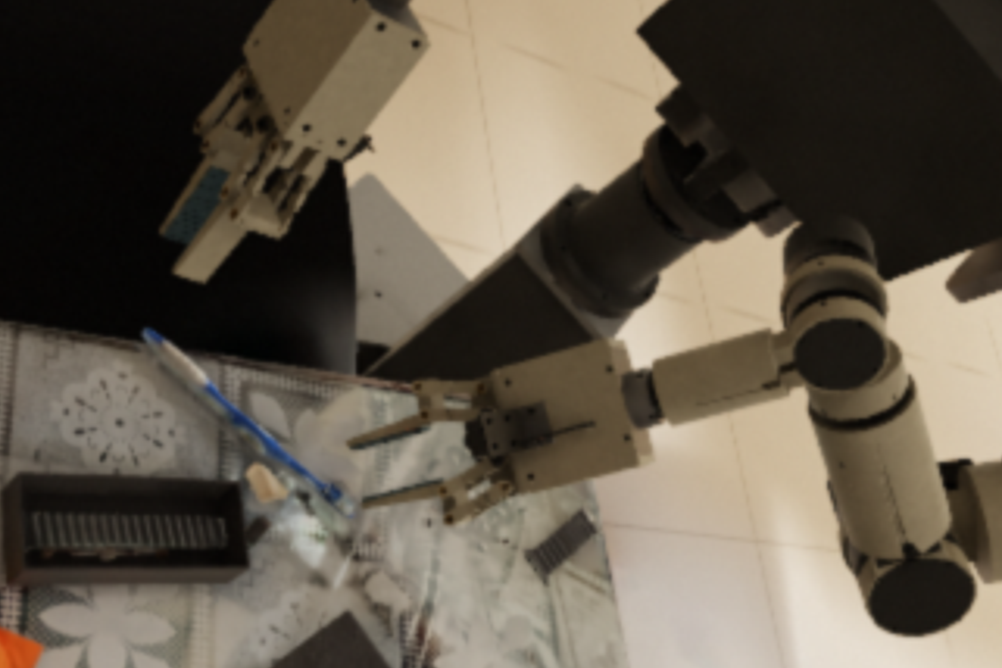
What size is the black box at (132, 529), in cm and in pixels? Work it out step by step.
Real span ≈ 15.3 cm
Opposite edges: (3, 529), (245, 529)
Apparent span = 245 − 3 = 242 px
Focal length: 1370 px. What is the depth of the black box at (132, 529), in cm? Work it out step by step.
Distance = focal length × real span / apparent span = 1370 × 15.3 / 242 = 86.6 cm
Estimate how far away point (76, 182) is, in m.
1.313
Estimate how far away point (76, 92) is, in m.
1.265
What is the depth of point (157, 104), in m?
1.272
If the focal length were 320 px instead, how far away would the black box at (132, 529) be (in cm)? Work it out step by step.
Distance = focal length × real span / apparent span = 320 × 15.3 / 242 = 20.2 cm
